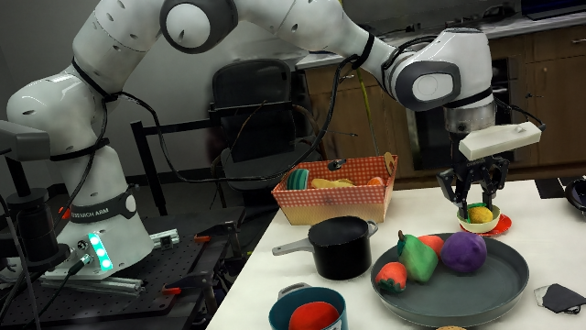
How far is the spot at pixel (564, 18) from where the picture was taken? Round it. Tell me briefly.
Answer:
Close to 98 inches.
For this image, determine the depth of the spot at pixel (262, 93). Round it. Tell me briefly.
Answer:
Roughly 106 inches.
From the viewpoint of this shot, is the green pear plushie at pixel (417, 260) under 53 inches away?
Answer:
Yes.
